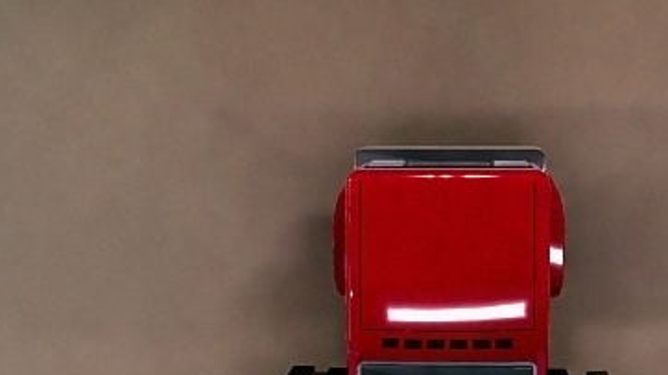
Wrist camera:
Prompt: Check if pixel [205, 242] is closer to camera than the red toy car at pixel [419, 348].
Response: no

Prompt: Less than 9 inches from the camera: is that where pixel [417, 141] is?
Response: yes

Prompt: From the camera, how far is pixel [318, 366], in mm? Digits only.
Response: 132

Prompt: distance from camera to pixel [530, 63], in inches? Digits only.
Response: 3.8

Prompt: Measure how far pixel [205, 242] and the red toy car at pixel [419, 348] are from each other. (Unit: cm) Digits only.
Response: 7.4

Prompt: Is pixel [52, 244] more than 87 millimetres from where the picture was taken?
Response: yes

